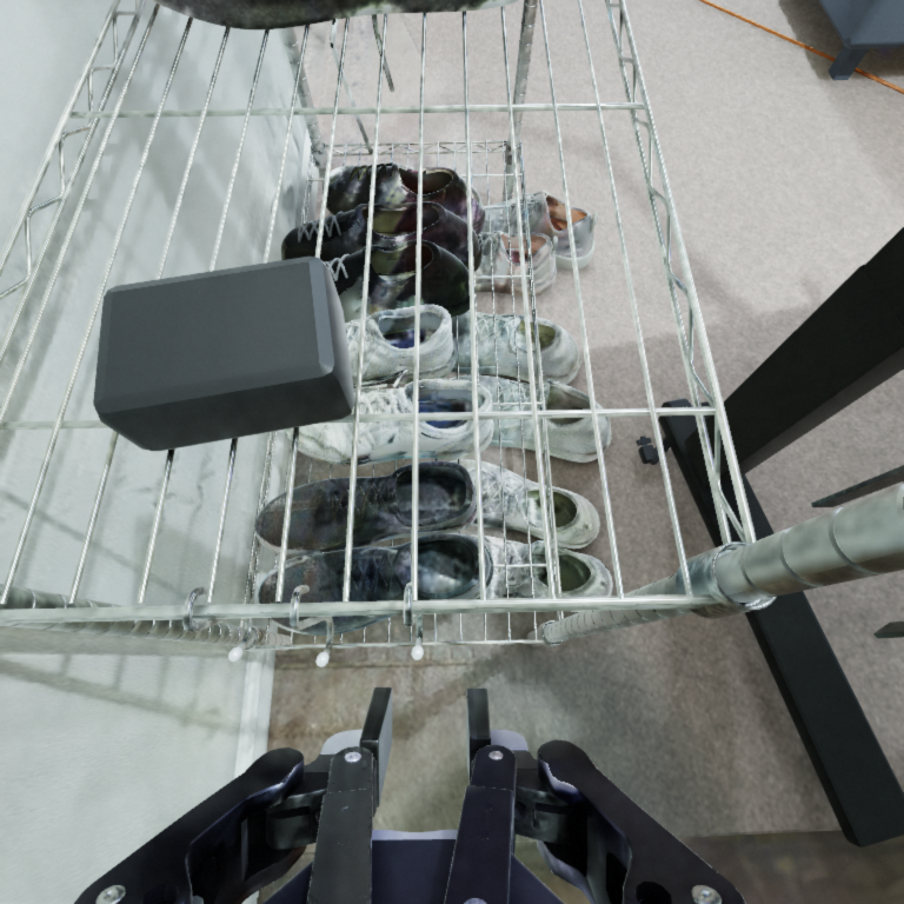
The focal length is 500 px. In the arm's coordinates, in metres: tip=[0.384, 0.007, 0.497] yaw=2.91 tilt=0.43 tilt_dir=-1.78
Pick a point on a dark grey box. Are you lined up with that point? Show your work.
Dark grey box: at (188, 394)
Where the gripper would land: (450, 676)
Offset right in the image ≈ -0.100 m
Offset up in the image ≈ 0.119 m
Image right, in the arm's axes = (cos(yaw), sin(yaw)) = (cos(2.91), sin(2.91)) = (-0.973, 0.230)
Image up, in the arm's axes = (-sin(yaw), cos(yaw)) = (-0.230, -0.973)
Move = offset right * image right + offset up * image up = -0.100 * (-0.973, 0.230) + 0.119 * (-0.230, -0.973) = (0.070, -0.139) m
New position = tip + move = (0.384, 0.007) + (0.070, -0.139) = (0.454, -0.132) m
Distance to move = sqrt(0.070^2 + (-0.139)^2) = 0.156 m
Lined up (within 0.02 m)? 0.156 >= 0.02, so no
